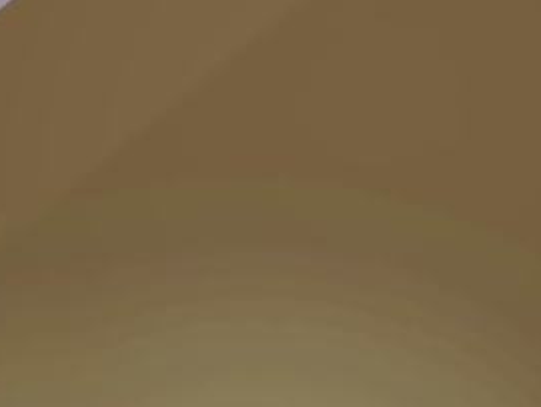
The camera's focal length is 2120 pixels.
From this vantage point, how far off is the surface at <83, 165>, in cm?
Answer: 68.8cm
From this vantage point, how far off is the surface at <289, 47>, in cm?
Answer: 68.3cm
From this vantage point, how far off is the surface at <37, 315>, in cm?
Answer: 70.2cm
